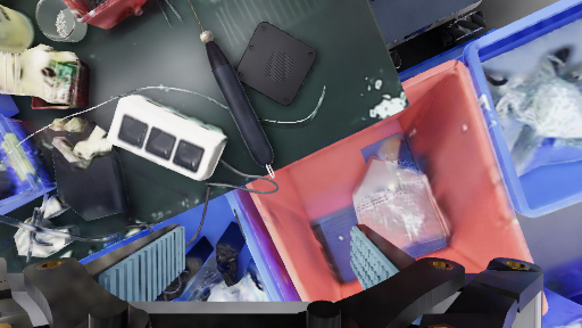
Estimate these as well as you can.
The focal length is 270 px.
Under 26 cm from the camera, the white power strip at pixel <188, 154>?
No
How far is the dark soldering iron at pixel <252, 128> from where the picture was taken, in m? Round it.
0.43 m
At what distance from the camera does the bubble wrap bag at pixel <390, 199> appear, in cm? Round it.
81 cm
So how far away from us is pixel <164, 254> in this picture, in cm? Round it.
12 cm
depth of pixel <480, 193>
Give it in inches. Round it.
24 in
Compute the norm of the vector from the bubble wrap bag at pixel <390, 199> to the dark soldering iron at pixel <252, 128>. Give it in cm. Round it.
54 cm
